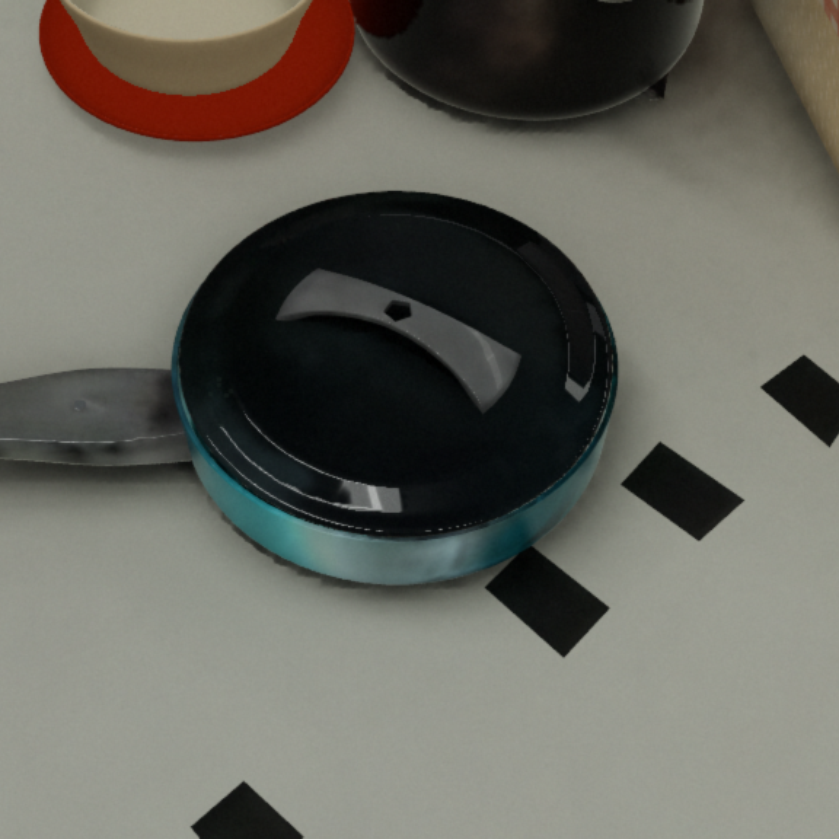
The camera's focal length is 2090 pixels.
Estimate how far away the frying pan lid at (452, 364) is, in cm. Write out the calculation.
Real size ≈ 11.0 cm
Edges: (179, 364), (613, 364)
Apparent size = 613 − 179 = 434 px
Depth = focal length × real size ÷ apparent size = 2090 × 11.0 ÷ 434 = 53.0 cm
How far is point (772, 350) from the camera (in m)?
0.58
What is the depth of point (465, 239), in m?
0.55
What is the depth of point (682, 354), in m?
0.58
